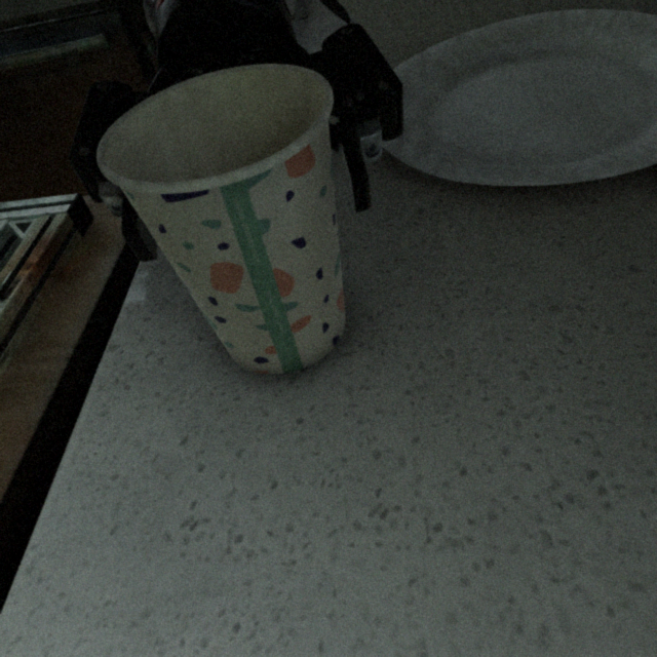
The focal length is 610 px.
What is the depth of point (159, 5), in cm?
31.1
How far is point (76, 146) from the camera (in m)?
0.278
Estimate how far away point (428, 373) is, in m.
0.261
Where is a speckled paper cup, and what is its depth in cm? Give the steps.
Position in the image: (199, 150)
Edge pixels: (211, 71), (227, 350)
Size in the image = √((227 - 211)² + (350 - 71)²) = 279 px
Actual size ≈ 11.8 cm
Depth = focal length × actual size / size in the image = 610 × 11.8 / 279 = 25.8 cm
